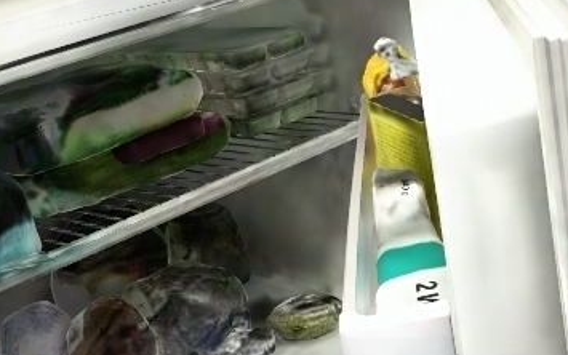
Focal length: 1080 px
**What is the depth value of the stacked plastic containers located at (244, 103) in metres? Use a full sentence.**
From where the picture was taken, the stacked plastic containers located at (244, 103) is about 1.28 m away.

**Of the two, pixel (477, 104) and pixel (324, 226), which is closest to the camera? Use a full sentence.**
For pixel (477, 104) versus pixel (324, 226), closer to the camera is pixel (477, 104).

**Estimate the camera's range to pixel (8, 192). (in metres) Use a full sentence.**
The camera is separated from pixel (8, 192) by 1.02 m.

